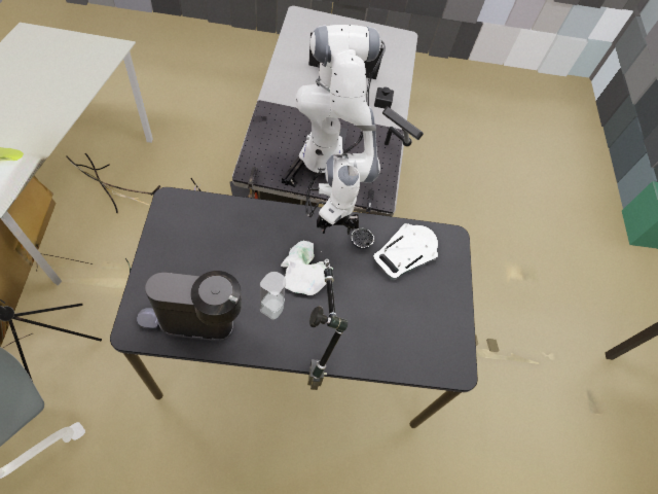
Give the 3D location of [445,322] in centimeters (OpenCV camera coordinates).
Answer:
(43.8, 28.4, 201.0)

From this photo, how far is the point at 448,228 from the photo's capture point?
222.4cm

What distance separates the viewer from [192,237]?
2071mm

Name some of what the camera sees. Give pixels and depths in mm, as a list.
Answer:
- white board (409,246): 2133 mm
- black coffee machine (184,316): 1707 mm

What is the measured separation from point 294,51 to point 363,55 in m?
1.119

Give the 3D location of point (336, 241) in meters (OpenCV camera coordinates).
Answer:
(0.031, -0.023, 2.134)

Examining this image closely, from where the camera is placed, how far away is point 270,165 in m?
2.275

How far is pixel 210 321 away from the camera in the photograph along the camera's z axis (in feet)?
5.443

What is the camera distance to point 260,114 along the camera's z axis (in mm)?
2411

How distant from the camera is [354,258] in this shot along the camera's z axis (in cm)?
210.3

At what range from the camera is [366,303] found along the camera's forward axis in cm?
201.4

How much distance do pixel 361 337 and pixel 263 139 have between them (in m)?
0.977

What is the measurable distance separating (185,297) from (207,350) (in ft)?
0.998

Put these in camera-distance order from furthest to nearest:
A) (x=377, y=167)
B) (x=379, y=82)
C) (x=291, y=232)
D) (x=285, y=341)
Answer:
(x=379, y=82), (x=291, y=232), (x=285, y=341), (x=377, y=167)

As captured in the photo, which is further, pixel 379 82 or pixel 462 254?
pixel 379 82

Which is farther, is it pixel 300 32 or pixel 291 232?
pixel 300 32

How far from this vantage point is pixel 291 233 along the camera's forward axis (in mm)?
2129

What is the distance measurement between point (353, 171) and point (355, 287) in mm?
498
